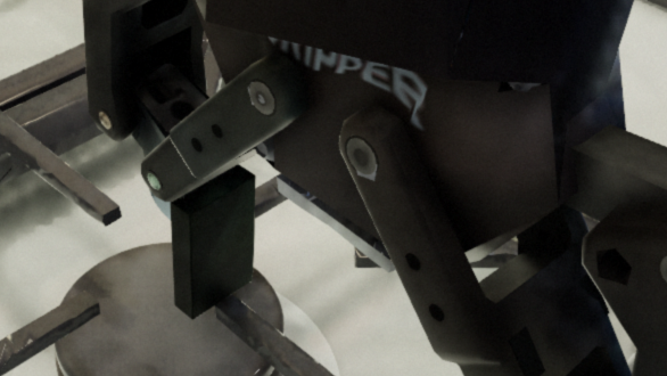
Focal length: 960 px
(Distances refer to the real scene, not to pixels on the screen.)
Question: Please give distance of the point at (533,247) from the point at (663,188). A rough figure will do. Tell me briefly.
Answer: Close to 0.05 m.

Question: Find the depth of the point at (628,272). A rough figure will do. Tell me briefly.
Answer: Looks like 0.14 m.

Question: Camera distance of the point at (101,49)? A rough figure will do. Tell me briefly.
Answer: Close to 0.21 m.

Question: Pick the farther one: the point at (196,285) or the point at (663,188). Tell me briefly.
Answer: My answer is the point at (196,285).

Question: From the camera, how far is the point at (14,239)? A rough figure will do. Tell me briefly.
Answer: Looks like 0.34 m.

